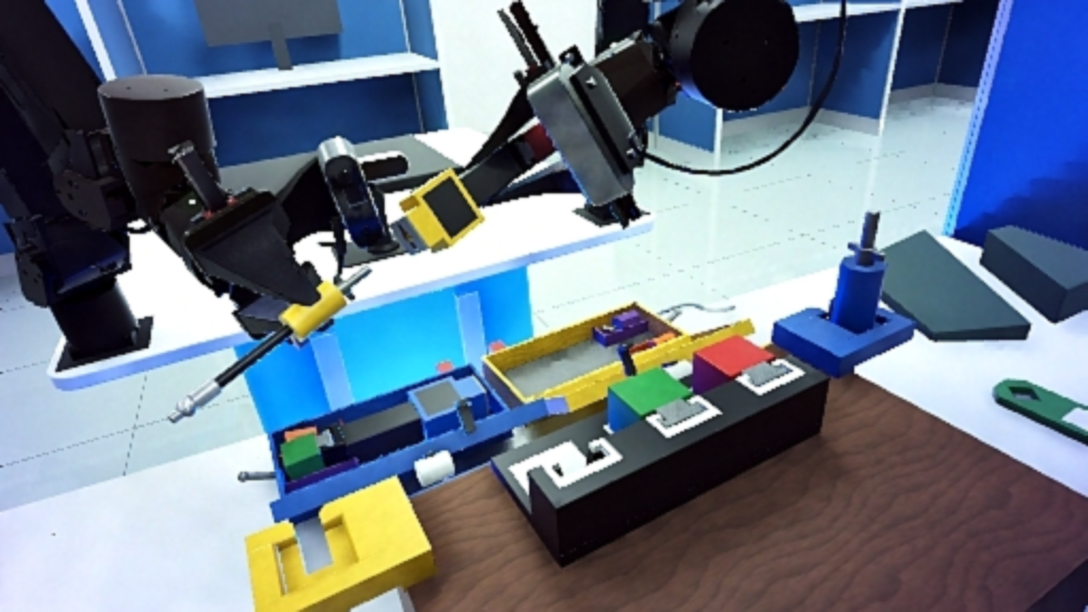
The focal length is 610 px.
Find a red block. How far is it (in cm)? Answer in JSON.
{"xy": [717, 366], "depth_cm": 25.2}
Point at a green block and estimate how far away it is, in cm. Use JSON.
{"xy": [644, 387], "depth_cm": 24.2}
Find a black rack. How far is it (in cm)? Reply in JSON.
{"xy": [615, 485], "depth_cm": 20.1}
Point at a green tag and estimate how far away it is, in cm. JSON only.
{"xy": [1052, 411], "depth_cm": 42.1}
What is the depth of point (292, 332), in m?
0.355
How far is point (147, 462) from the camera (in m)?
1.613
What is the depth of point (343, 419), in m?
0.460
